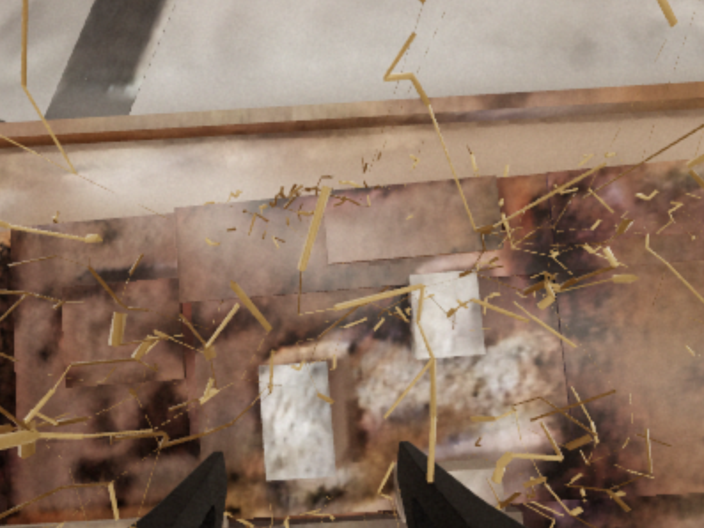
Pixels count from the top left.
[request] From the brown architectural model near (45, 381), how far is the point at (440, 484) (metres)?
[reply] Roughly 0.186 m
[request] checking depth order, the point at (440, 484) or the brown architectural model near (45, 381) nearer the camera?
[reply] The point at (440, 484)
[request] Tell me the distance between the point at (674, 250) and the point at (628, 411). In metres, please.
[reply] Roughly 0.077 m
[request] What's the distance to the point at (602, 472) from the camera position (metres)?
[reply] Roughly 0.169 m
[request] Has the point at (628, 411) got more than 0.09 m of space between it and the camera?
[reply] Yes
[request] Guess how far the point at (511, 225) is from the lens. In metres, please.
[reply] Roughly 0.184 m
[request] Where along the depth axis is the point at (657, 220), counting from the camera (metres)?
[reply] Roughly 0.193 m
